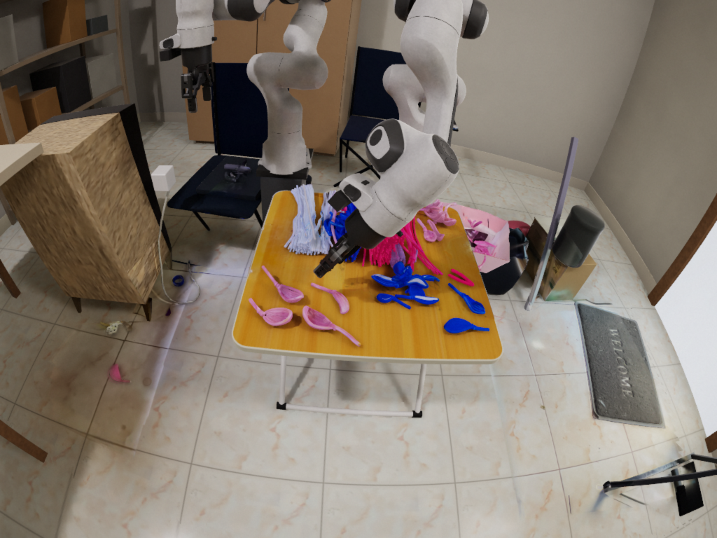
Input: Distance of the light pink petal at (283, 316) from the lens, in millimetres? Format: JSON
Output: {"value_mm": 705}
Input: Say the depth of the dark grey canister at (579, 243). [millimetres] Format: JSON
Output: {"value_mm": 1251}
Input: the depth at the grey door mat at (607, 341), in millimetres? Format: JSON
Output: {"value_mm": 1358}
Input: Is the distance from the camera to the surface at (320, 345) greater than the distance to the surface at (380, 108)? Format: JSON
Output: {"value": false}
